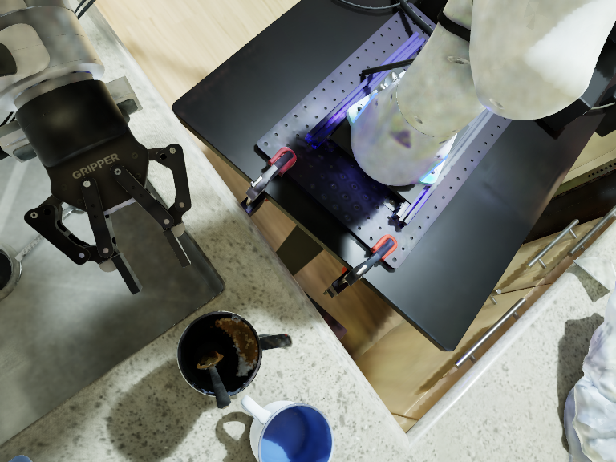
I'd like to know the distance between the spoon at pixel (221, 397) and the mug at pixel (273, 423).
194 mm
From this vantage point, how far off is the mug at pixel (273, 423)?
613 mm
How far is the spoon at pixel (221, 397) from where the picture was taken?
448 mm
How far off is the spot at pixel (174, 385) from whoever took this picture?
603 mm
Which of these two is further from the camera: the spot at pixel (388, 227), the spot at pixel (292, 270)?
The spot at pixel (292, 270)
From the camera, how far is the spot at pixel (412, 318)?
724 mm
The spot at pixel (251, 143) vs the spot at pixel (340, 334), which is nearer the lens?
The spot at pixel (251, 143)
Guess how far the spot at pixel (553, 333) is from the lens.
773 mm
